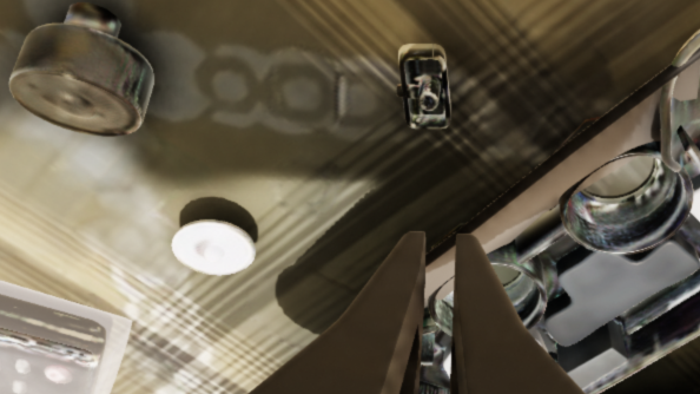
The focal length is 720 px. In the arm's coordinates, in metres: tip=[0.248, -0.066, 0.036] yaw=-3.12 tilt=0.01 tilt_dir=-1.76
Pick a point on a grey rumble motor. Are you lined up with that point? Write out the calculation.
Grey rumble motor: pixel (72, 71)
Spot straight below the gripper: (451, 88)
Error right in the picture ≈ -0.076 m
Error up in the picture ≈ 0.013 m
Picture right, in the arm's axes = (cos(yaw), sin(yaw)) = (cos(-3.12), sin(-3.12)) = (-1.000, -0.022)
Picture up, in the arm's axes = (-sin(yaw), cos(yaw)) = (0.022, -1.000)
Move = error right × picture right + error up × picture up = -0.076 × (-1.000, -0.022) + 0.013 × (0.022, -1.000) = (0.076, -0.011) m
Goal = tip + move = (0.248, -0.066) + (0.076, -0.011) = (0.324, -0.077) m
Distance to move = √(0.076² + (-0.011)²) = 0.077 m
Lined up (within 0.02 m)? 0.077 ≥ 0.02, so no
